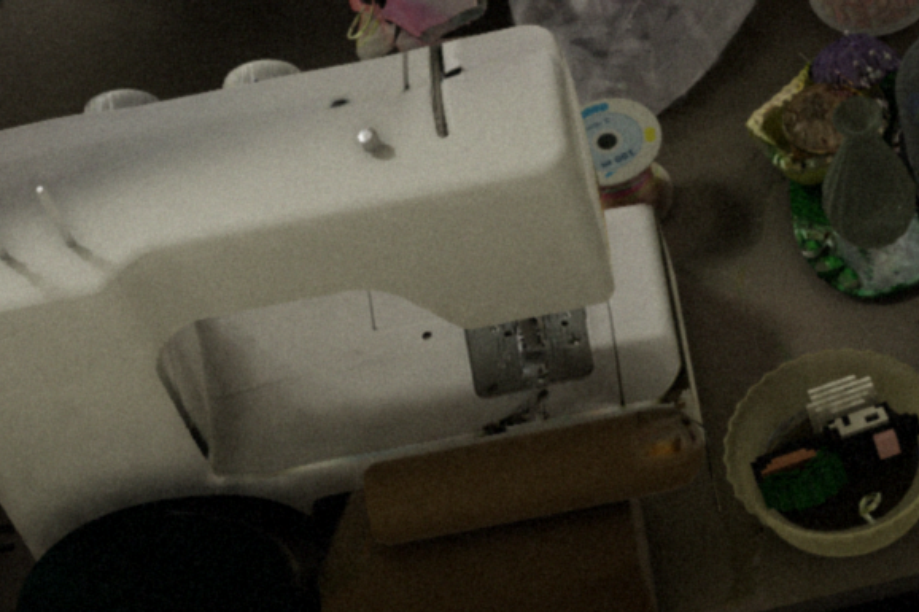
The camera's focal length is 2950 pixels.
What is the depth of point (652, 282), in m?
1.689
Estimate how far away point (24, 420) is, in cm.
157.2
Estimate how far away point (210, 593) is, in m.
1.600
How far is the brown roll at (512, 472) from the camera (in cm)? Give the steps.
Actual size ~ 18.7 cm
Opposite edges: (364, 488), (708, 453)
Size in the image = sqrt((708 - 364)**2 + (488 - 453)**2) = 346 px
Distance from the camera = focal length * actual size / size in the image = 2950 * 18.7 / 346 = 159.4 cm
